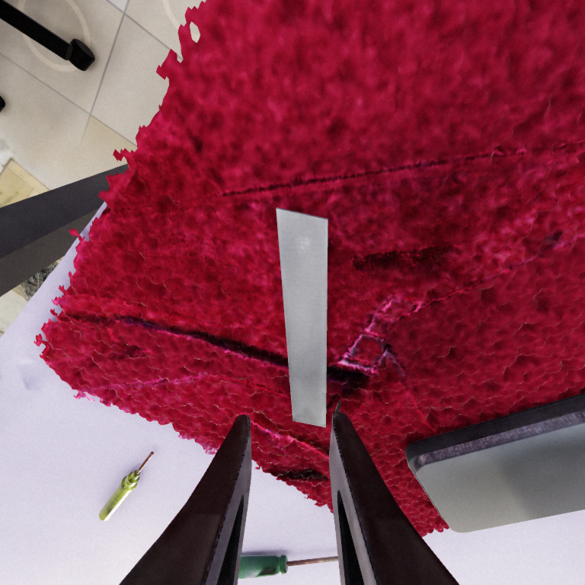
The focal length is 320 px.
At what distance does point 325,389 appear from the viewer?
0.449 ft

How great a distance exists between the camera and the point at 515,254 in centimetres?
10.6

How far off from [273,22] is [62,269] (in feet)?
0.353

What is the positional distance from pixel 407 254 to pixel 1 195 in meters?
1.328

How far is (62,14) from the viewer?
0.764 meters

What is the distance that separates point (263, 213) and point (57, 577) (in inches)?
14.80

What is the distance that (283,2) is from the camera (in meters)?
0.077

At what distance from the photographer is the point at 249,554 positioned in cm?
24.0

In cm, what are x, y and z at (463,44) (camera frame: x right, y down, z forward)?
(4.2, -6.0, 7.8)

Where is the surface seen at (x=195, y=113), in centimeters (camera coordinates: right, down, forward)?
(-2.7, -4.9, 8.7)

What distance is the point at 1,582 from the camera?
0.935 feet

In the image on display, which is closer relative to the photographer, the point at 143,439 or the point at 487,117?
the point at 487,117

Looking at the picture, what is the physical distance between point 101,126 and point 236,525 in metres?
1.088

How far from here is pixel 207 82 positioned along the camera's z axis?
84 millimetres

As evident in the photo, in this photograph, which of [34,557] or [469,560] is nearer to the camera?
[469,560]

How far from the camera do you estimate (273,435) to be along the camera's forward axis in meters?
0.158

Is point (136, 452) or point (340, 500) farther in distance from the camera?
point (136, 452)

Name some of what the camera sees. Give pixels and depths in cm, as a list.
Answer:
- dark grey rounded slab [474, 491]: 15.4 cm
- small yellow-green screwdriver [103, 516]: 19.9 cm
- office chair [44, 34]: 71.3 cm
- grey metal blade [305, 263]: 10.7 cm
